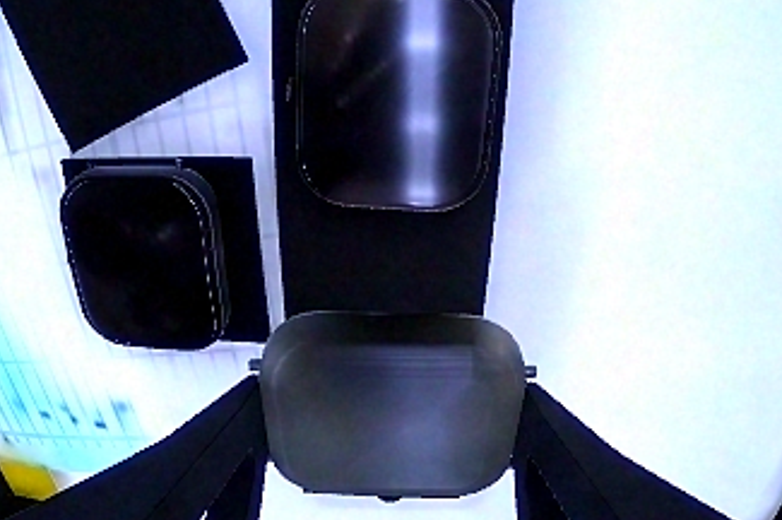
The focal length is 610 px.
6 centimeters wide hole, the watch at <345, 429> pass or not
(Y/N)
Y
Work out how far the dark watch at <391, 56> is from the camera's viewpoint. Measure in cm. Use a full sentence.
The dark watch at <391, 56> sits 11.5 centimeters from the camera.
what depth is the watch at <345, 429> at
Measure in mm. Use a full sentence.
The watch at <345, 429> has a depth from the camera of 106 millimeters.
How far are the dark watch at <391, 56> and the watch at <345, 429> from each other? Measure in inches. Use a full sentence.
Taking depth into account, the dark watch at <391, 56> and the watch at <345, 429> are 2.8 inches apart.
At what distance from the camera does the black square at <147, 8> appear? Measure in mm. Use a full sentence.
Looking through the camera, the black square at <147, 8> is about 122 millimeters away.
